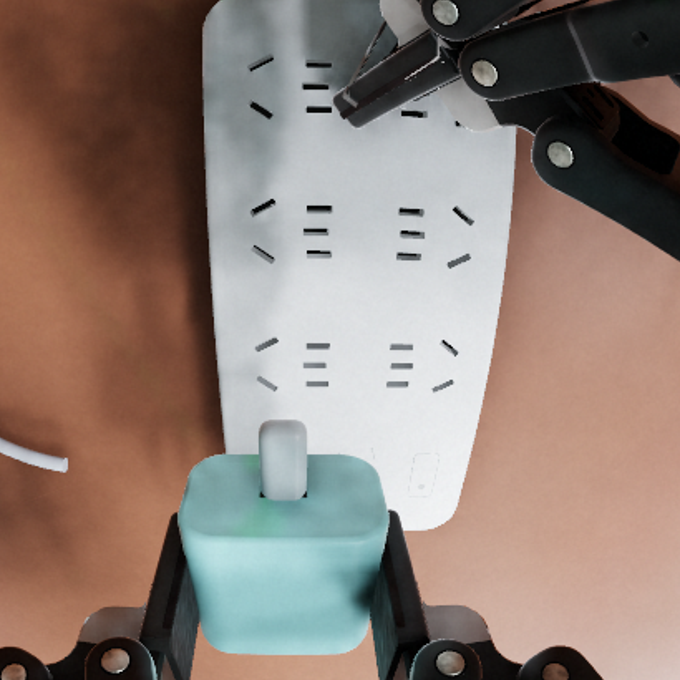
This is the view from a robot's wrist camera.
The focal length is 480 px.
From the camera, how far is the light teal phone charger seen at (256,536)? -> It's about 8.6 cm away.
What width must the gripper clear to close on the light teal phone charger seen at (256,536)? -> About 4.0 cm.
